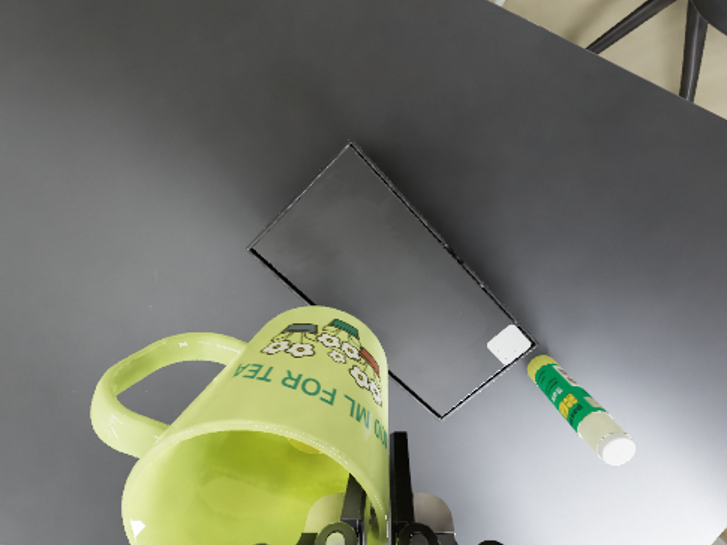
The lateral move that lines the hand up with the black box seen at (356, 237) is 1.7 centimeters left.
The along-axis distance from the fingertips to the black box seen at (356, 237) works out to 10.2 centimeters.
